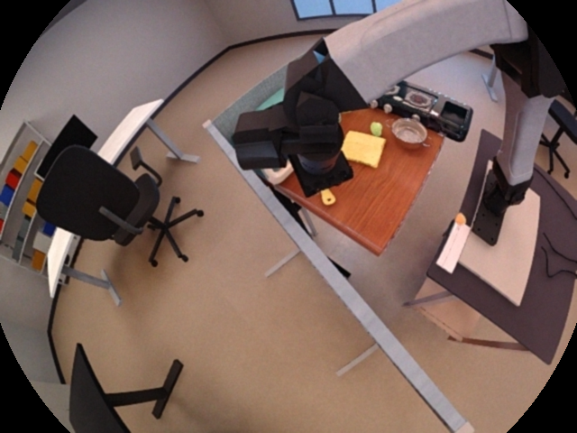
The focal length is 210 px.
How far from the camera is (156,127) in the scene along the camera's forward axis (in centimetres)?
161.5

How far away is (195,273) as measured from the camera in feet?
4.409

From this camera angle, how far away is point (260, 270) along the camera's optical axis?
122.2 centimetres

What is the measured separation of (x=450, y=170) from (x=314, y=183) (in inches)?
52.97

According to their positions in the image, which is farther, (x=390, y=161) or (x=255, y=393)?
(x=255, y=393)

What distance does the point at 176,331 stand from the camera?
1182 mm

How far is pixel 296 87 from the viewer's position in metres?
0.145

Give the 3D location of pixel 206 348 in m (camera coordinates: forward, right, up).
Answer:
(1.079, -0.517, -0.827)

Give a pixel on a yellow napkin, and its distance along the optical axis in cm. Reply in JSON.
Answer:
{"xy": [370, 152], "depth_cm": 48.7}

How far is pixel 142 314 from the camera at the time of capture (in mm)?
1321

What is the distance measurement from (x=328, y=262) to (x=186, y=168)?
2.086 metres

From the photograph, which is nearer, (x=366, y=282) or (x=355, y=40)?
(x=355, y=40)

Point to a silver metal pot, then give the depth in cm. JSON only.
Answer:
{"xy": [406, 128], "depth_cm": 49.7}

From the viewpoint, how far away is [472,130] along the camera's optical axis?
1.177 metres

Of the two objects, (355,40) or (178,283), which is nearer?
(355,40)

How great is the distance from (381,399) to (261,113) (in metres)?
1.239

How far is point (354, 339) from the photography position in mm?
901

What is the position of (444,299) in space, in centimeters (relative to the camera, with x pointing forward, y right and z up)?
(42.3, 41.3, -21.8)

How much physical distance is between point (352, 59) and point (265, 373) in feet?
4.192
